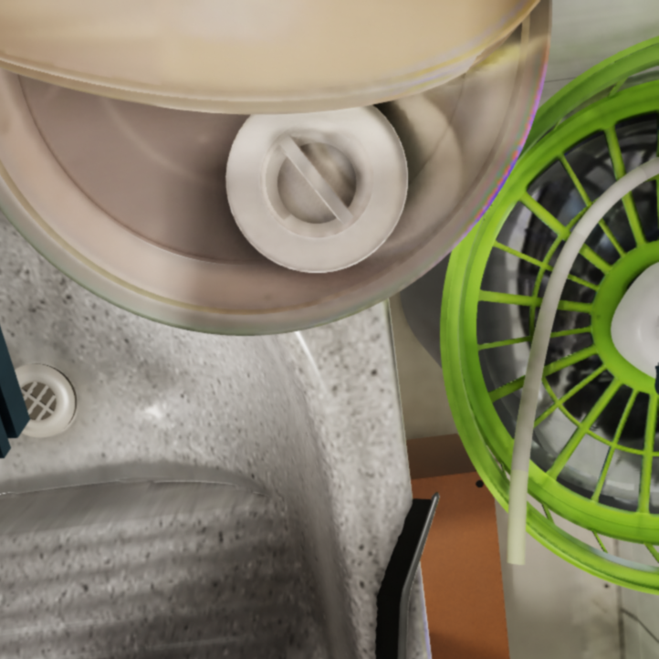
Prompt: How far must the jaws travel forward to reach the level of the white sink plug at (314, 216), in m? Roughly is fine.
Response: 0.06 m

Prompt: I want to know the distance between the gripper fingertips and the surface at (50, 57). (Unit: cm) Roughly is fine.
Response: 6 cm

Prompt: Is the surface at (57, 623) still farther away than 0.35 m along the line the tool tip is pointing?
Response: No

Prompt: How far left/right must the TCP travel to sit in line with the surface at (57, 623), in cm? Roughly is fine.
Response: 17 cm left

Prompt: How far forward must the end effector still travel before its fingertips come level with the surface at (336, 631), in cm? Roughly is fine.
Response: 17 cm

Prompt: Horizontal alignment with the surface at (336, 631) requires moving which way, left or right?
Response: Right

